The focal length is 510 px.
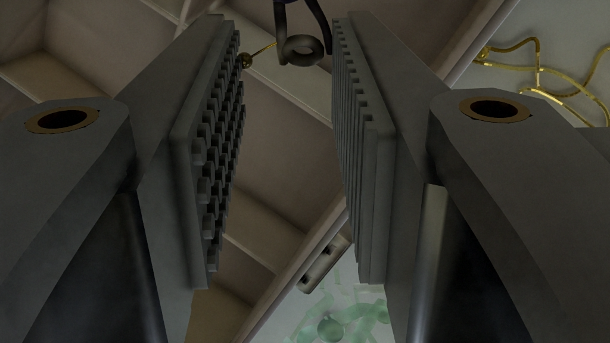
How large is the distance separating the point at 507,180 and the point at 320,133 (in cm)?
17.8

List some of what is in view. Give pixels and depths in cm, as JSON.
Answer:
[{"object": "mint green ribbon necklace", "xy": [333, 323], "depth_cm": 26.5}, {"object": "gold jewelry", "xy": [539, 90], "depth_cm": 17.4}, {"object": "black earring", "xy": [317, 55], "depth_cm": 10.3}]

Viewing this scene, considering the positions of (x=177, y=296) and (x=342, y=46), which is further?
(x=342, y=46)

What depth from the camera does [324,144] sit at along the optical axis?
0.21 m

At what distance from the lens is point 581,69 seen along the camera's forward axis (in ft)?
0.55

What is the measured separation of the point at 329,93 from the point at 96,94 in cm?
12.3

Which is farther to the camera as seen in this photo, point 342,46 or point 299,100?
point 299,100

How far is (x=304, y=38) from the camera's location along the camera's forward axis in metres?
0.10

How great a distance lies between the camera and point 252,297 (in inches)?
11.09

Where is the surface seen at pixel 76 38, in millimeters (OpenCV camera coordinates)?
(-106, -62, 239)

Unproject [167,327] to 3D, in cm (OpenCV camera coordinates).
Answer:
(-1.4, 1.6, 5.2)

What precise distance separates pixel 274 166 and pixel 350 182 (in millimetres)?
158

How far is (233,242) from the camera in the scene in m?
0.22

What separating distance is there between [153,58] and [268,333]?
0.564 ft

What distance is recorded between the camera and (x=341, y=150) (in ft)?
0.29

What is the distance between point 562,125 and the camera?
4.2 cm

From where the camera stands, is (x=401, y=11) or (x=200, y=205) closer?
(x=200, y=205)

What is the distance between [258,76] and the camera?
0.18 metres
